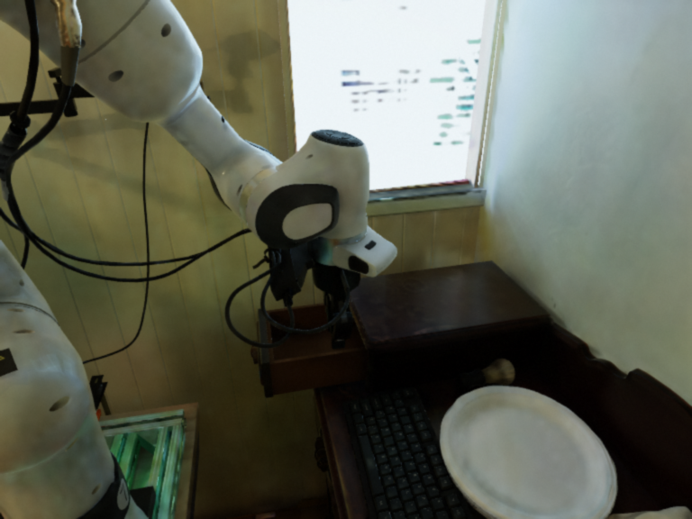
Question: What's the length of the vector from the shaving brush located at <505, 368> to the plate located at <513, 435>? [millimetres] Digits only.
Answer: 143

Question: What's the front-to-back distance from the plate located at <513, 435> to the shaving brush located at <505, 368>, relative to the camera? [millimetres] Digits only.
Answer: 114

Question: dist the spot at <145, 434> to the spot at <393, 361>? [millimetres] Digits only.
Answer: 452

